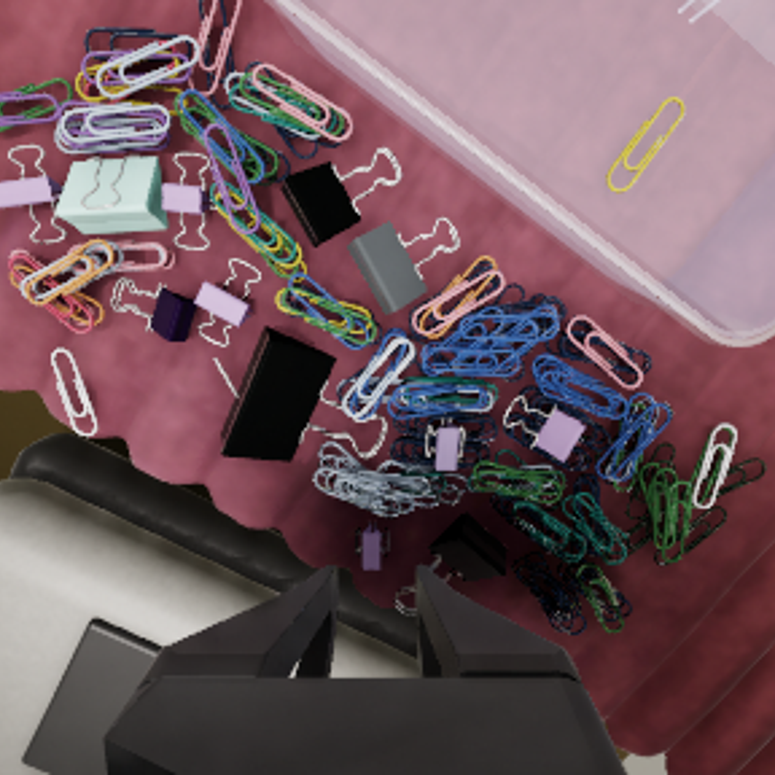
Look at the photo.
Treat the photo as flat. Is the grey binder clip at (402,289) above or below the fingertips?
Above.
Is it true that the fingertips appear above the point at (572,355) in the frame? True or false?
False.
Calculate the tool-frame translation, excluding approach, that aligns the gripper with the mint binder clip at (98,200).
Left by 0.076 m, up by 0.114 m.
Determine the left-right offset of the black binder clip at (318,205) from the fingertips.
Left by 0.016 m.
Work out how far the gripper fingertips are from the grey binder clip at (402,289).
Approximately 0.091 m.
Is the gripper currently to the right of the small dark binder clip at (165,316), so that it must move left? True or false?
True.
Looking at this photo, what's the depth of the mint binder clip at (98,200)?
Approximately 0.136 m.
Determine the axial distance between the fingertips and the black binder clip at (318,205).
Approximately 0.009 m.
